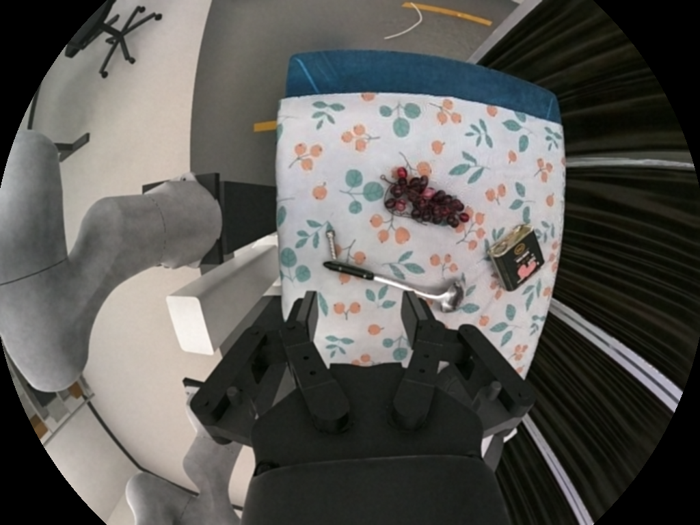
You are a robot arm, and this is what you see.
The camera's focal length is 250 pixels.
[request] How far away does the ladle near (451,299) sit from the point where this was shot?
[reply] 39.8 cm
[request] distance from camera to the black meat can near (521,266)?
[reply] 38.4 cm
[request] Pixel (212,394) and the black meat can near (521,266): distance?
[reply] 48.6 cm
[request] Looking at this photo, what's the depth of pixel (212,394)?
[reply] 7.5 cm
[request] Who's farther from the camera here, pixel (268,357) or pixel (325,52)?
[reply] pixel (325,52)
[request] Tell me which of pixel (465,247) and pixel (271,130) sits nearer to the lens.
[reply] pixel (465,247)
